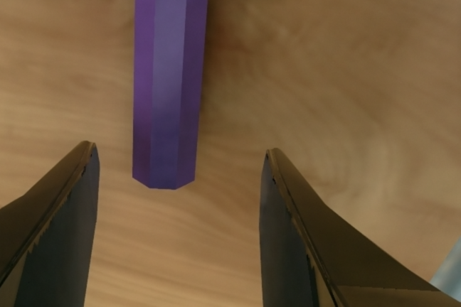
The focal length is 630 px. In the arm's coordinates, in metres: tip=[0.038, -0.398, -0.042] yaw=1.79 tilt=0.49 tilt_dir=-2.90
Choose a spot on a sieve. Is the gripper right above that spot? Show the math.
Sieve: at (166, 119)
Going straight down, the gripper lands at: (169, 124)
Offset right in the picture ≈ -0.001 m
Offset up in the picture ≈ 0.001 m
Picture right, in the arm's axes = (cos(yaw), sin(yaw)) = (cos(1.79), sin(1.79)) = (-0.217, 0.976)
Picture up, in the arm's axes = (-sin(yaw), cos(yaw)) = (-0.976, -0.217)
Move = offset right * picture right + offset up * picture up = -0.001 * (-0.217, 0.976) + 0.001 * (-0.976, -0.217) = (-0.001, -0.001) m
Goal = tip + move = (0.038, -0.398) + (-0.001, -0.001) = (0.037, -0.399) m
Distance to move = sqrt((-0.001)^2 + (-0.001)^2) = 0.001 m
Lined up (within 0.02 m)? 0.001 < 0.02, so yes
